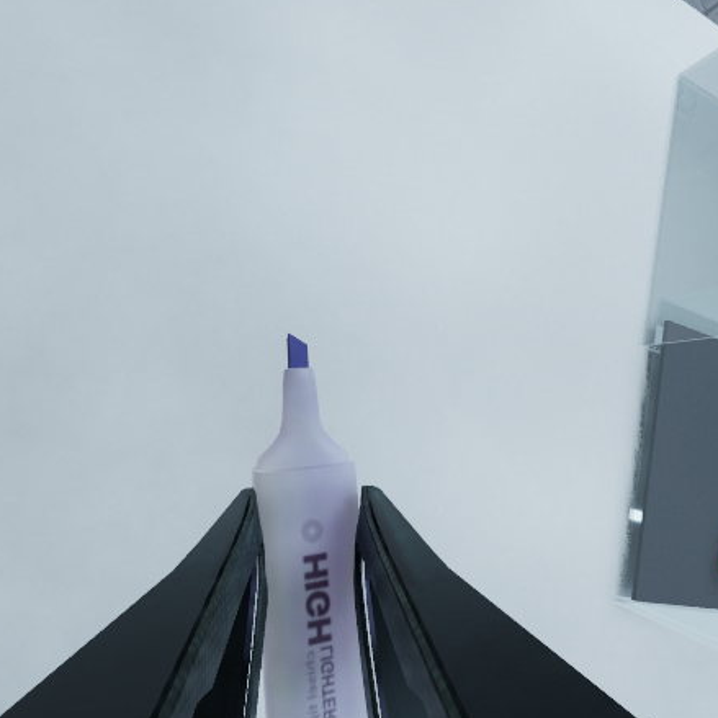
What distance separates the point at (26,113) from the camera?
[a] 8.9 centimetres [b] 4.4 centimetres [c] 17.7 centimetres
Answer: [c] 17.7 centimetres
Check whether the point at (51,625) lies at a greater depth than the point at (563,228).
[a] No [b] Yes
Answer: [a] No
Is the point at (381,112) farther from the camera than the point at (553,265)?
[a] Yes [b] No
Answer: [b] No
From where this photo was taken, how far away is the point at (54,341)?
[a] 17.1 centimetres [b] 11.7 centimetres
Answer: [a] 17.1 centimetres
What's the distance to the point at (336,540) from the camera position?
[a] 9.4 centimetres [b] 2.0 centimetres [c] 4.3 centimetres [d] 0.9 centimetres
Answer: [a] 9.4 centimetres
